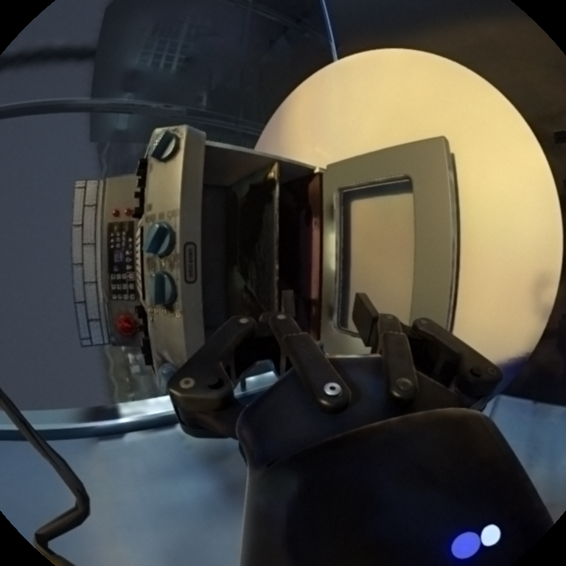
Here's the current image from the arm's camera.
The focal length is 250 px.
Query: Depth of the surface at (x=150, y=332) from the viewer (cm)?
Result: approx. 29.9 cm
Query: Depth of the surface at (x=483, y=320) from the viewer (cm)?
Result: approx. 27.8 cm
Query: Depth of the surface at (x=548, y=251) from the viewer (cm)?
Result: approx. 19.1 cm
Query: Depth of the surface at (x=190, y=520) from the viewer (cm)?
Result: approx. 44.3 cm
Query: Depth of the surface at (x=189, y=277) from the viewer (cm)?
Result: approx. 28.5 cm
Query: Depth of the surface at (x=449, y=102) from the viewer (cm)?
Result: approx. 26.6 cm
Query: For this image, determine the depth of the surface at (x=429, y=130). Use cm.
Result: approx. 31.0 cm
